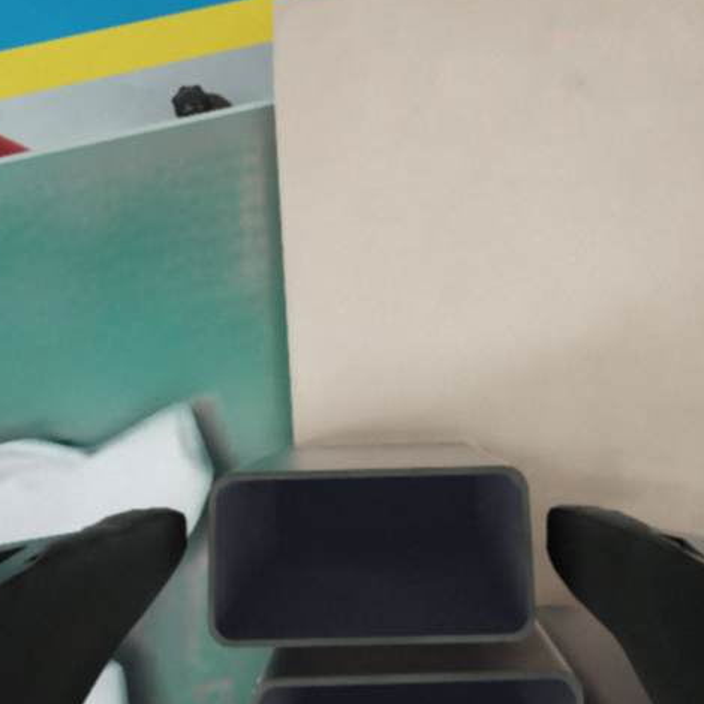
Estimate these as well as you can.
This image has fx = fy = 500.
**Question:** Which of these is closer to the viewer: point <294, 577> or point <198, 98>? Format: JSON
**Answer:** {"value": "point <294, 577>"}

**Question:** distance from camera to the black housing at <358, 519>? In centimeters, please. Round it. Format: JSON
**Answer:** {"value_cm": 13}

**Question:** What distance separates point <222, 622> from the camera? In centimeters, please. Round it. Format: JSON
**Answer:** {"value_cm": 9}

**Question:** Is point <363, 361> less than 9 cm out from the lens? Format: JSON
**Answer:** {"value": false}

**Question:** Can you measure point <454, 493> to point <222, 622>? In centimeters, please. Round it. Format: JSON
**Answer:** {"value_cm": 7}

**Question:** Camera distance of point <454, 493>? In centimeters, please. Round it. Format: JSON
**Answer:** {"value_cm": 13}

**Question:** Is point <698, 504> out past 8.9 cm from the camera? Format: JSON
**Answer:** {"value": true}

